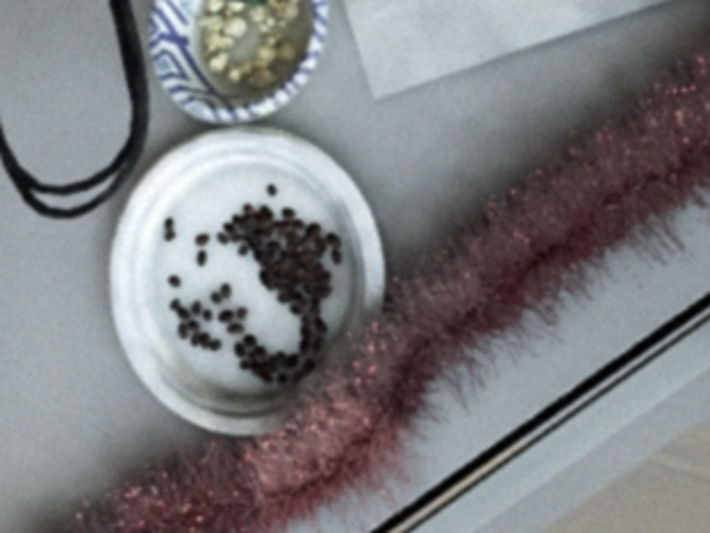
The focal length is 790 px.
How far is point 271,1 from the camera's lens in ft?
1.895

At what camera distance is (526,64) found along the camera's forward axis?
0.534m

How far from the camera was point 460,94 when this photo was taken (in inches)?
21.63

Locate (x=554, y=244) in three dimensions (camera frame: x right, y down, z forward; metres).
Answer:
(0.126, -0.017, 0.508)

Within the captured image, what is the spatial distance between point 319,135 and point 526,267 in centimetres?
18.2

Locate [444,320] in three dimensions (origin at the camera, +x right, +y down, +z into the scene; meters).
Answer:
(0.058, 0.031, 0.522)

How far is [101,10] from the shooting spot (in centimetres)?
64.1

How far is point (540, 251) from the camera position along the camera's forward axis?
0.512 metres

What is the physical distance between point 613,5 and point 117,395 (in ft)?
1.561

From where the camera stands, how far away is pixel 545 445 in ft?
4.295

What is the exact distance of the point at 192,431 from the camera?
63.1 centimetres

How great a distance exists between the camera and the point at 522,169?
1.771 feet

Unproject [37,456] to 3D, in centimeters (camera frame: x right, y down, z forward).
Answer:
(-25.9, 14.9, 67.7)

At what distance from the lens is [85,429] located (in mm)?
662
